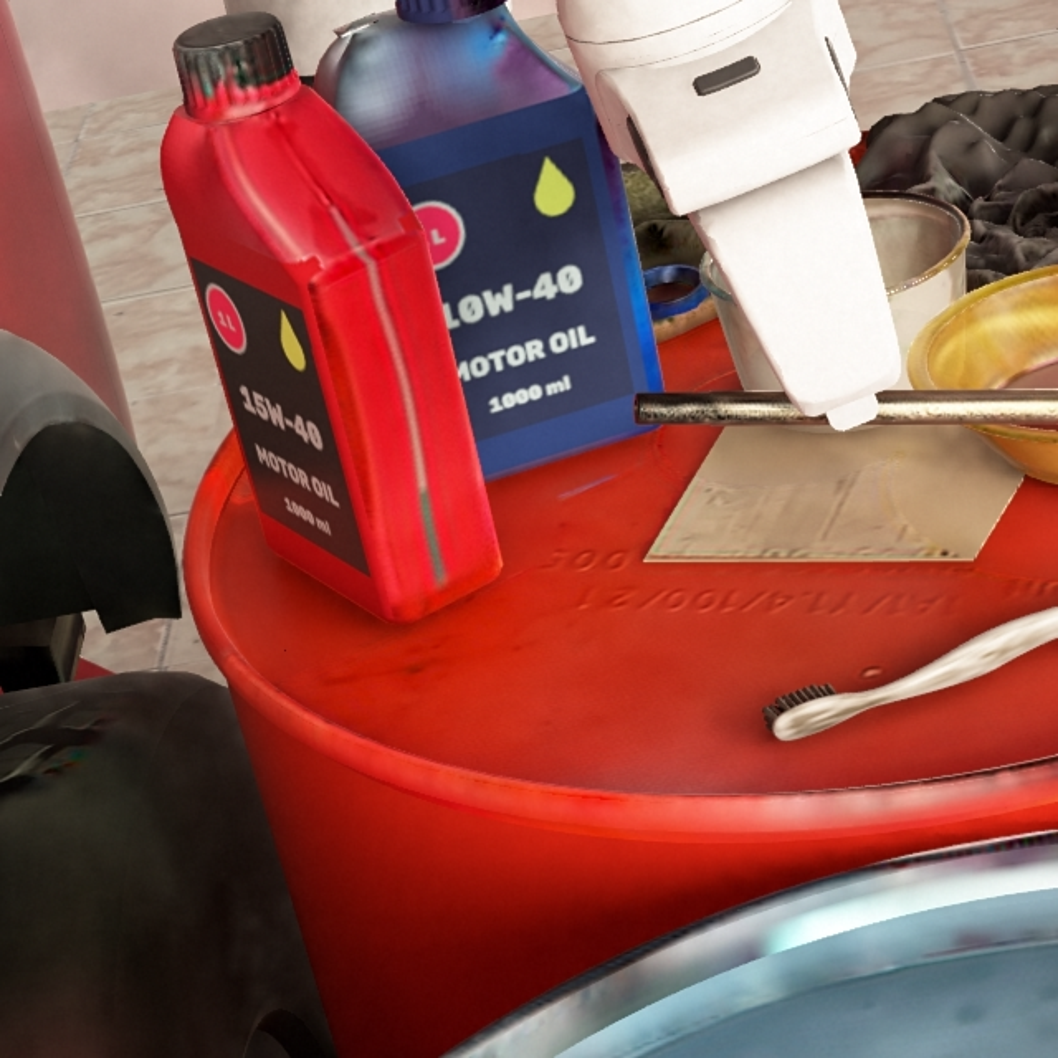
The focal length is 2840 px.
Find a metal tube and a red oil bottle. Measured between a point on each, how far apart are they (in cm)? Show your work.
Metal tube: pixel (1029, 409), depth ≈ 101.4 cm
Red oil bottle: pixel (369, 424), depth ≈ 105.5 cm
Offset in the image plane ≈ 23.8 cm
Depth offset = 105.5 - 101.4 = 4.1 cm
Distance = √(offset in the image plane² + depth offset²) = √(23.8² + 4.1²) = 24.2 cm
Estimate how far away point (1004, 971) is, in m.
0.876
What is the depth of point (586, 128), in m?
1.130
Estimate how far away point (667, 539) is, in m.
1.113
